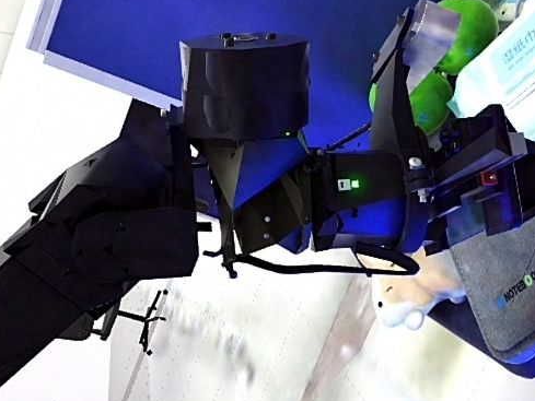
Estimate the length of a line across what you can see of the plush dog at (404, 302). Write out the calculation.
True span: about 10.5 cm
Opposite edges: (373, 302), (435, 303)
Span in pixels = sqrt((435 - 373)^2 + (303 - 302)^2) = 62 px
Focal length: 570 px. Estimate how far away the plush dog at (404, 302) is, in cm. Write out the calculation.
Depth = focal length * true span / span in pixels = 570 * 10.5 / 62 = 96.5 cm
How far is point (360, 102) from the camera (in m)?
0.640
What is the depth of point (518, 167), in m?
0.294
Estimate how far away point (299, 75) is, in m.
0.265
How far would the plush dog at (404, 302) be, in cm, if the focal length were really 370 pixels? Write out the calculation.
Depth = focal length * true span / span in pixels = 370 * 10.5 / 62 = 62.7 cm
